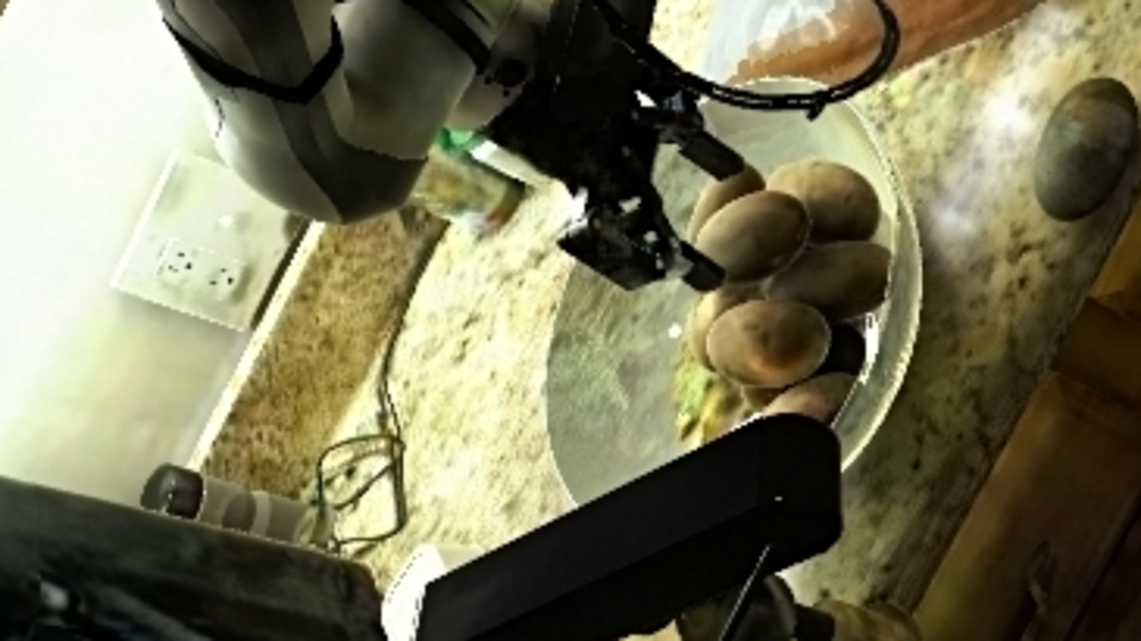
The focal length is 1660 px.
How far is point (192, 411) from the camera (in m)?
1.39
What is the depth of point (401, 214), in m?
1.41
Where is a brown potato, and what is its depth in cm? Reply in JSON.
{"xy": [754, 248], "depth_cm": 95.7}
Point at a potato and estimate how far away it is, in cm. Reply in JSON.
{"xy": [1095, 123], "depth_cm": 88.6}
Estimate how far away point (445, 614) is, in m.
0.54
